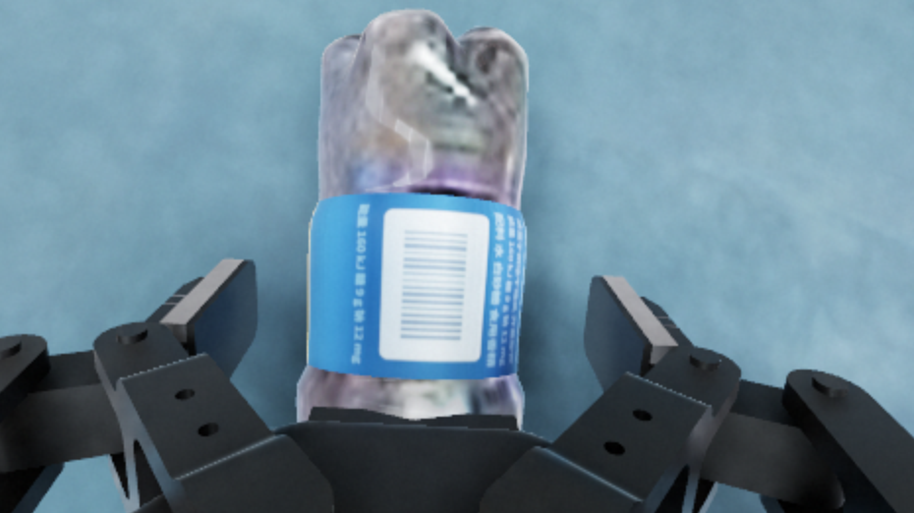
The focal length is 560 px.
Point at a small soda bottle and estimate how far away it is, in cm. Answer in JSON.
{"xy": [409, 103], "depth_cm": 13.0}
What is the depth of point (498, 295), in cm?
13.1
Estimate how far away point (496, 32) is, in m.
0.14
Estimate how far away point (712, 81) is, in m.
0.20
